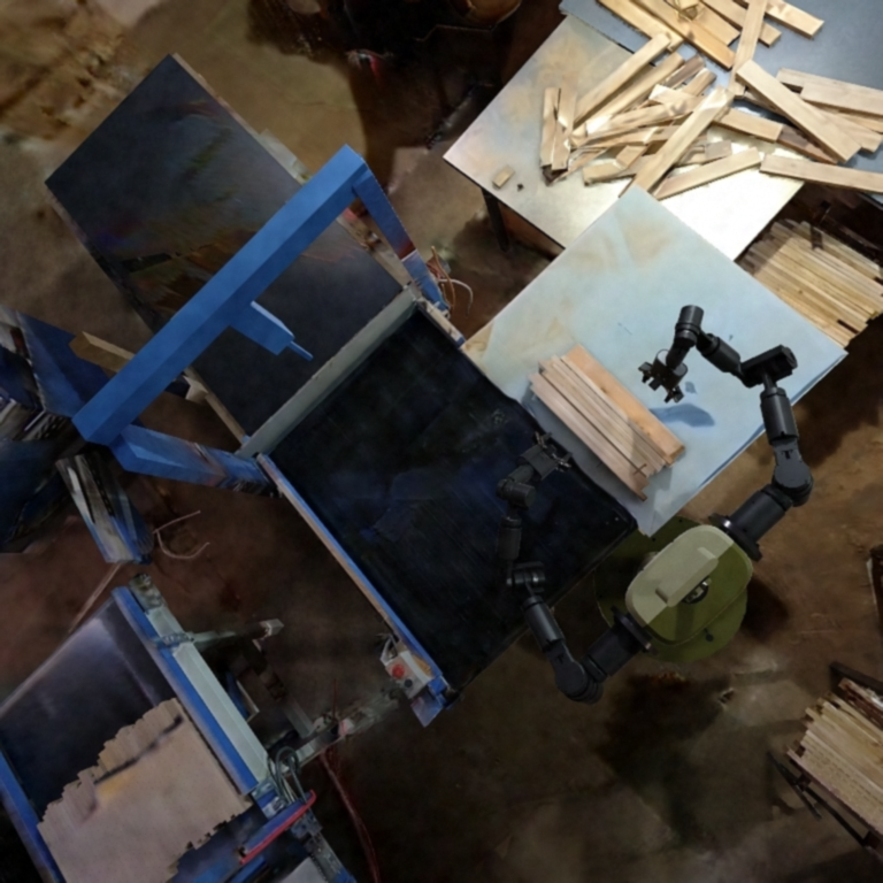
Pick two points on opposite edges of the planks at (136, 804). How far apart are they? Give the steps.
Real span ~ 45.8 cm
Endpoints: (98, 764), (183, 854)
Span in pixels = sqrt((183 - 98)**2 + (854 - 764)**2) = 124 px
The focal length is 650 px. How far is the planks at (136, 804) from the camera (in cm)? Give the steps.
Distance = focal length * real span / span in pixels = 650 * 45.8 / 124 = 240.1 cm
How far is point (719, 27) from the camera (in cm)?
255.9
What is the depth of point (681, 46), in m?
2.607
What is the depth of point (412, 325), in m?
2.437
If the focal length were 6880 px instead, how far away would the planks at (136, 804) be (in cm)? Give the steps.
Distance = focal length * real span / span in pixels = 6880 * 45.8 / 124 = 2541.2 cm
